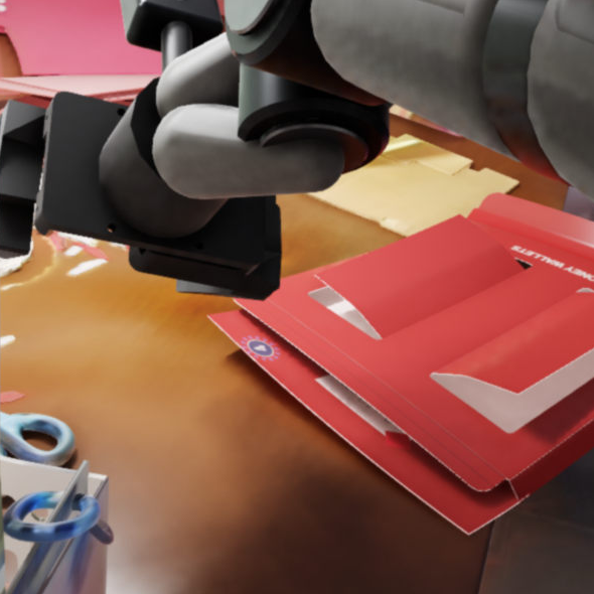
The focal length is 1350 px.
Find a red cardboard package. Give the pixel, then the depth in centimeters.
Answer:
[390,351], 73.7 centimeters

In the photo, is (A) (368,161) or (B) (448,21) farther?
(A) (368,161)

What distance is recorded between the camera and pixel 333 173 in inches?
19.86

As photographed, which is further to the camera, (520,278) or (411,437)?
(520,278)

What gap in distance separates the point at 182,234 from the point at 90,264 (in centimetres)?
24.5

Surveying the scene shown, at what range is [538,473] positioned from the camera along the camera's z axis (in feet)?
2.230

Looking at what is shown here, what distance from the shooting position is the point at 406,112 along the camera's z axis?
3.400ft

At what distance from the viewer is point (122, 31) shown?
3.610 ft

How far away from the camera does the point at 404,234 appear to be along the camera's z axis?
88.3 centimetres

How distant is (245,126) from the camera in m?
0.506

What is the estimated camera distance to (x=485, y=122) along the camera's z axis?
1.114ft

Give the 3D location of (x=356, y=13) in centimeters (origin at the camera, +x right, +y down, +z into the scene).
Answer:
(1.7, -8.2, 39.2)

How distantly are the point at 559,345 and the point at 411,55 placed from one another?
1.303ft

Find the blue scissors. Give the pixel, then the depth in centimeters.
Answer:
[84,514], 45.0 centimeters

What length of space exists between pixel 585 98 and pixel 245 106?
0.239m

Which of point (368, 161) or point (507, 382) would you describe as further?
point (507, 382)

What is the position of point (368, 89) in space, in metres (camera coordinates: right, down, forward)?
(0.022, -0.064, 0.415)

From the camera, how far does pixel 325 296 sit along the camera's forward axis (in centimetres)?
79.7

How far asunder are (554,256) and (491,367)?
0.156 meters
